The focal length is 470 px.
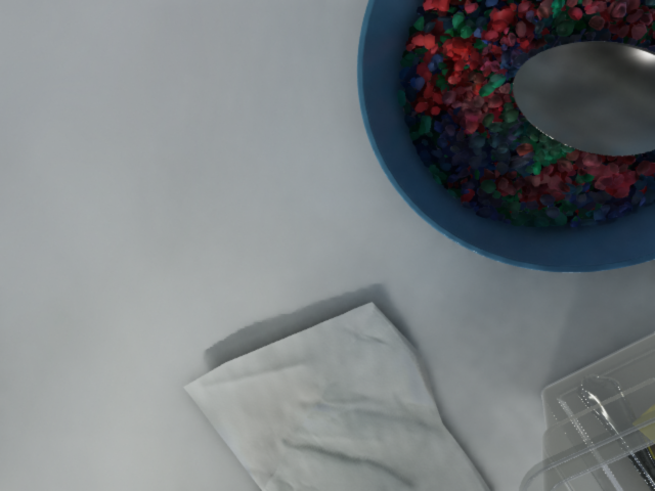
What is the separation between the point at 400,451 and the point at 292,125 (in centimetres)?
20.7

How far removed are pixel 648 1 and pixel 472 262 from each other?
142 mm

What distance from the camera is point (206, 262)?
11.99 inches

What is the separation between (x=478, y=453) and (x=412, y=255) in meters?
0.123

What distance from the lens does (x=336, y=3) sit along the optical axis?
0.270m

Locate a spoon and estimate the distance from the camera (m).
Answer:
(590, 83), 0.202 m

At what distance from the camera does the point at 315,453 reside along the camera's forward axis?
0.959 feet

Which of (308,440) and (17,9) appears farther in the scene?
(17,9)

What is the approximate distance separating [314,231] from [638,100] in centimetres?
17.3

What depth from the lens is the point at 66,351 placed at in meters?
0.337

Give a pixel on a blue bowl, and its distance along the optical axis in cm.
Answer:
(378, 74), 21.6 cm

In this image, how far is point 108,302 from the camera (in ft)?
1.066

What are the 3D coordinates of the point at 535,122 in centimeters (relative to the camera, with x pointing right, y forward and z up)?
(9.0, 20.1, 5.3)

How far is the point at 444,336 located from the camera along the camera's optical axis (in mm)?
273

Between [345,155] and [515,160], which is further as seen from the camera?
[345,155]

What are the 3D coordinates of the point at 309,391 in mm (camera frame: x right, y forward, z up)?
(-11, 289, -90)

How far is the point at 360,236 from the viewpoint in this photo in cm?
27.9

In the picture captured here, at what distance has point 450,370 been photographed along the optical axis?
27.4 cm

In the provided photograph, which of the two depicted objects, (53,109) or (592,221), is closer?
(592,221)
